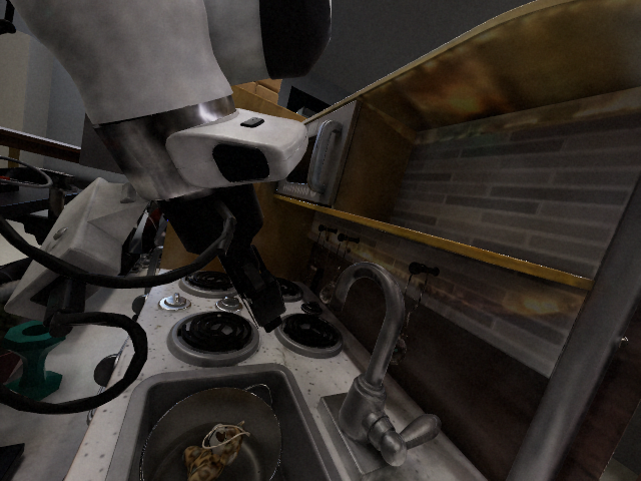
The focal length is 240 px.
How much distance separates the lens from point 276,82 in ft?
2.02

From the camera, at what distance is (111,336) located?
1.07m

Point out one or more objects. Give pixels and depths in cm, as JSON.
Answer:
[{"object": "toy leopard", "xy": [220, 455], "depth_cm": 24.2}, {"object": "faucet", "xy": [380, 352], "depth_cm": 24.8}, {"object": "hanging utensil", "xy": [401, 347], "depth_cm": 33.6}, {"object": "tap lever", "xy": [430, 424], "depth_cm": 24.1}]

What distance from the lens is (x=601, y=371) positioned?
192 millimetres

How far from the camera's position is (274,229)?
666 millimetres

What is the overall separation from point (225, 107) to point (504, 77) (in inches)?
10.46

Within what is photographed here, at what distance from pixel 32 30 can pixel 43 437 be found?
3.452 feet

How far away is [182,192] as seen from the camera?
5.90 inches

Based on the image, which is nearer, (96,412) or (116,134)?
(116,134)

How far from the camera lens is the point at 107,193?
6.55 inches

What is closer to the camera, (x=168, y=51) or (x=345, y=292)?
(x=168, y=51)

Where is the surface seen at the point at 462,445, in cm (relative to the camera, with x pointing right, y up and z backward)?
(17.5, -25.3, -29.1)

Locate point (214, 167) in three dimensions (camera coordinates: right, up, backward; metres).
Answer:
(-0.064, 0.044, -0.142)

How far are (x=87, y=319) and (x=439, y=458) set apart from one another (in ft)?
1.21

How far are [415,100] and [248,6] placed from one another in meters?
0.23

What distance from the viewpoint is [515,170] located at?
0.886 ft

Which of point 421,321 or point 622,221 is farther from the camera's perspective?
point 421,321

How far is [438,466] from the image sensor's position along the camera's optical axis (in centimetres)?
26.4
